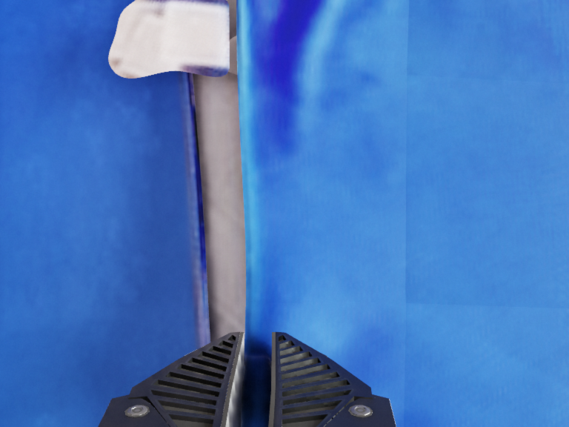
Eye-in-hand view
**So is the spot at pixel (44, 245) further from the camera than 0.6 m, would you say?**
no

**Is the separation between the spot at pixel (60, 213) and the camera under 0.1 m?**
no

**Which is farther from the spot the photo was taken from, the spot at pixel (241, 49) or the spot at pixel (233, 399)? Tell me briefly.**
The spot at pixel (241, 49), I'd say.

